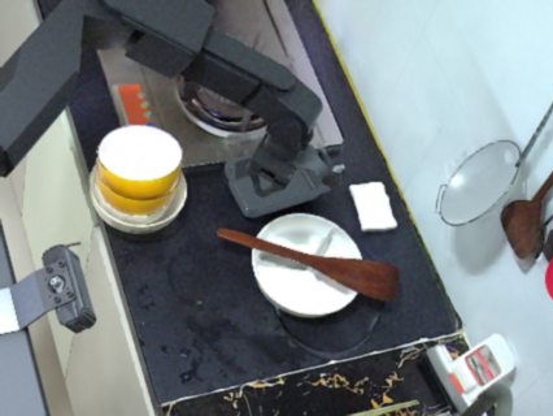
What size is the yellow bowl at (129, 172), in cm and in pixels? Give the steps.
True span ≈ 13.0 cm
Edges: (98, 162), (181, 162)
Span in pixels = 181 − 98 = 83 px
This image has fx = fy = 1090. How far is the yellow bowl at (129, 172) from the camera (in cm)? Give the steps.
Distance = focal length × true span ÷ span in pixels = 1090 × 13.0 ÷ 83 = 170.7 cm
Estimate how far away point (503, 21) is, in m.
1.634
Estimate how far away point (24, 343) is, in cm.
116.5
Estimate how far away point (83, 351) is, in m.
2.121
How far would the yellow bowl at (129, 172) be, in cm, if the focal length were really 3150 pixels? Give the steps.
Distance = focal length × true span ÷ span in pixels = 3150 × 13.0 ÷ 83 = 493.4 cm
